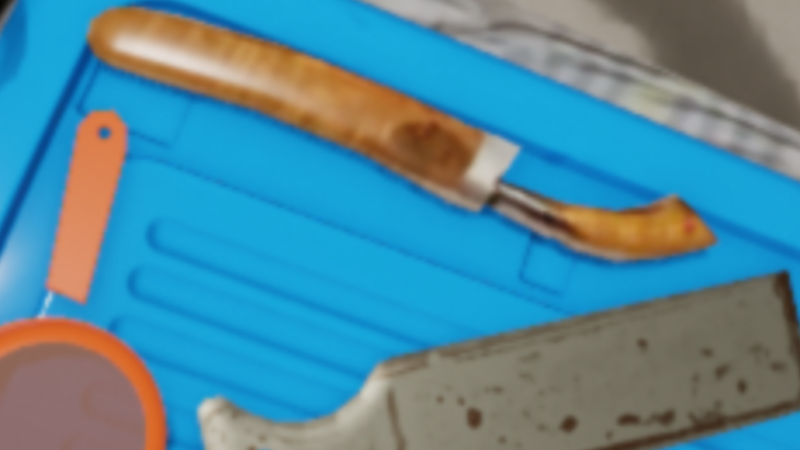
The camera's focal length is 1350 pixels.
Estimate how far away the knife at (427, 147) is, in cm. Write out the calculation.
Physical size: about 38.3 cm
Edge pixels: (94, 20), (695, 249)
Size in pixels = sqrt((695 - 94)^2 + (249 - 20)^2) = 643 px
Depth = focal length * physical size / size in pixels = 1350 * 38.3 / 643 = 80.4 cm
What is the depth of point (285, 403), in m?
0.775
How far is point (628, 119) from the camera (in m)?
0.857
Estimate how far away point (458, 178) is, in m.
0.805
